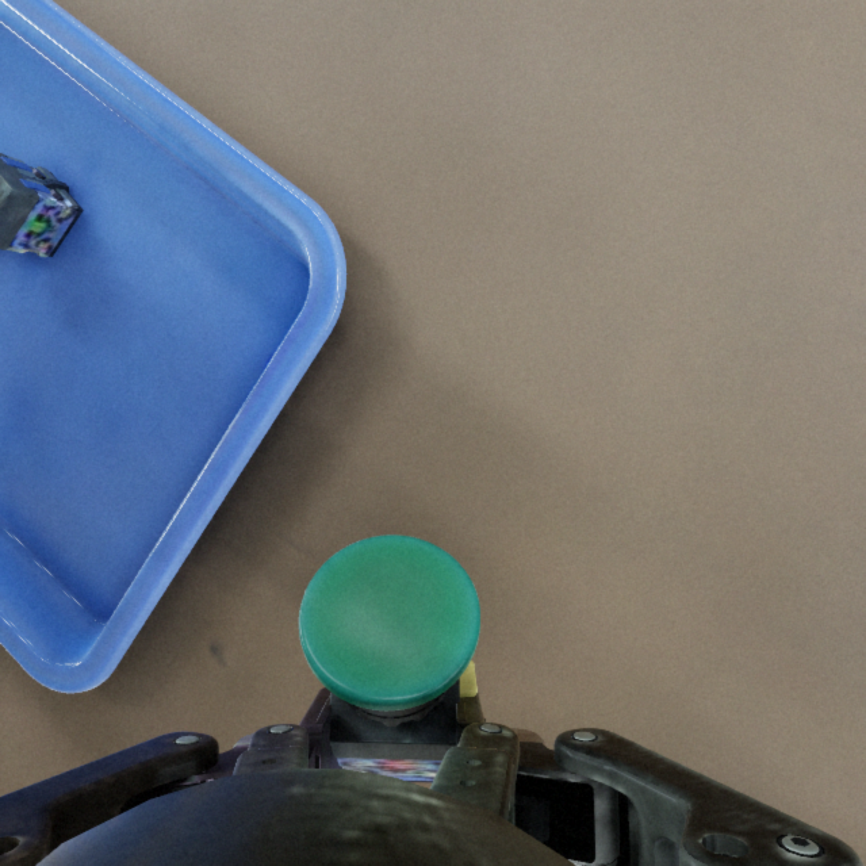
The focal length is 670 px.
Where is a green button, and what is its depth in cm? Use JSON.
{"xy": [368, 597], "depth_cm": 13.8}
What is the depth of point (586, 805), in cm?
12.6
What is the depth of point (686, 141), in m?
0.236
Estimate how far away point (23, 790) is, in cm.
10.9
